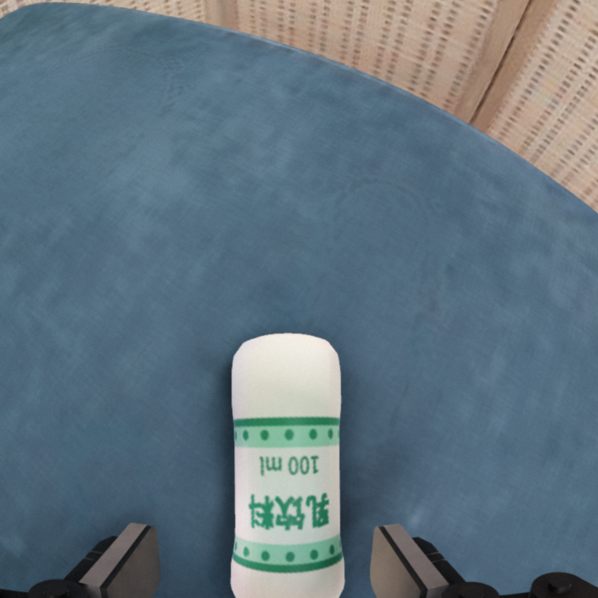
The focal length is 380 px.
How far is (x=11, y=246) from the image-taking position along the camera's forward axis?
16.2 centimetres

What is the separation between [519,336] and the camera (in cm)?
16.3

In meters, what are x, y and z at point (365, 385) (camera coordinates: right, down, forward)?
(0.027, 0.035, 0.151)

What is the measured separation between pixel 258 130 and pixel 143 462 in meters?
0.178

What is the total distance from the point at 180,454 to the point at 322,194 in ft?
0.446

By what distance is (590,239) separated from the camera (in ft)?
0.624

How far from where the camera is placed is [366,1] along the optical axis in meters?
0.430

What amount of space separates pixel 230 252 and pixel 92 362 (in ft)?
0.259

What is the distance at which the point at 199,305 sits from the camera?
0.519 ft

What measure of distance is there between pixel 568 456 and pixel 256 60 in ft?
0.985

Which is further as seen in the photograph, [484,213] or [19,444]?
[484,213]

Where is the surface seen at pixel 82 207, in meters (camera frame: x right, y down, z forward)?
(-0.113, -0.048, 0.173)

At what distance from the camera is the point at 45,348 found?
14.5 centimetres

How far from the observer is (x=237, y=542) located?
0.102 metres

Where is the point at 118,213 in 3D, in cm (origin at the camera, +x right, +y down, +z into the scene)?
(-9.1, -4.3, 17.3)

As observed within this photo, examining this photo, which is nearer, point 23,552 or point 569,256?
point 23,552

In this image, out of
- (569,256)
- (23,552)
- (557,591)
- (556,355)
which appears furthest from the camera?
(569,256)

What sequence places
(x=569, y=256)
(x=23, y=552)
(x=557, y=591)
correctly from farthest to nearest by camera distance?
(x=569, y=256)
(x=23, y=552)
(x=557, y=591)

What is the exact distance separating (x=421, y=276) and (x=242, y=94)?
0.153m

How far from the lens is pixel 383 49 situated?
0.488 m

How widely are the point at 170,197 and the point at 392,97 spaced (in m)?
0.154

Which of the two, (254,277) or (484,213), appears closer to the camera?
(254,277)

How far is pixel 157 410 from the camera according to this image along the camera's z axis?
5.54 inches
